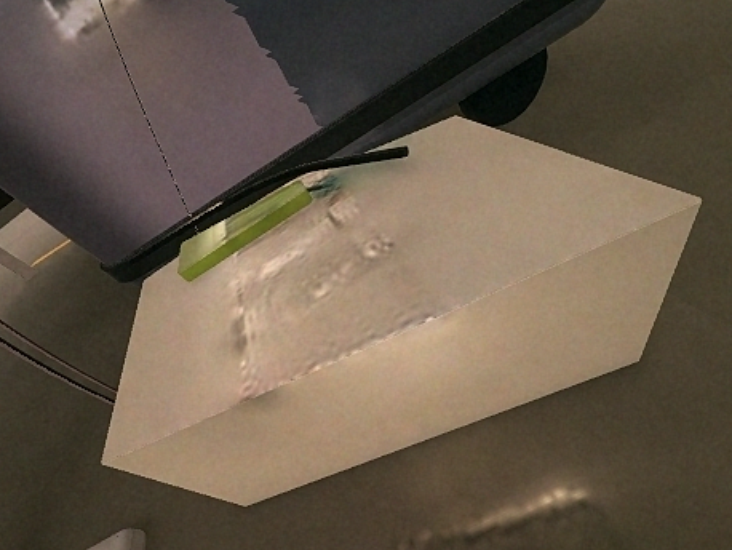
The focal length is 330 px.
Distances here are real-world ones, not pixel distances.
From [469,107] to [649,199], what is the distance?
396 mm

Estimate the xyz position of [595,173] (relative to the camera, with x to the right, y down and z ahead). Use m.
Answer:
(0.121, -0.054, 0.195)

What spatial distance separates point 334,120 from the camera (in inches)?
14.61

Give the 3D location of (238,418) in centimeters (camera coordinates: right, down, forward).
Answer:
(-7.8, 8.7, 18.4)

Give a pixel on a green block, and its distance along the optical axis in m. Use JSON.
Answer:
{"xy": [214, 251], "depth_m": 0.281}

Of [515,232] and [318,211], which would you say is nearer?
[515,232]

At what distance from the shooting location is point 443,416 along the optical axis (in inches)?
9.79

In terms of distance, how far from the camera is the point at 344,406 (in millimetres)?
205

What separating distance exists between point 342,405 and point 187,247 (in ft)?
0.733

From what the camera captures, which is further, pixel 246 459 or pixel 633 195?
pixel 246 459

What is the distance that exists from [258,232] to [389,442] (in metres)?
0.211

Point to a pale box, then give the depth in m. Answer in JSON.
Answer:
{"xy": [334, 312], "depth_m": 0.195}

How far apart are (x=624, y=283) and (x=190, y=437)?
261 millimetres

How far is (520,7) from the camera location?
37.7cm

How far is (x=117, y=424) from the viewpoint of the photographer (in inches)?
7.77

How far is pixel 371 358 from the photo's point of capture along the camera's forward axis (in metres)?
0.178

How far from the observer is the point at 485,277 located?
0.174 metres

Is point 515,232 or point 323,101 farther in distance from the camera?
point 323,101

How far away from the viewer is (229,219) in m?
0.310
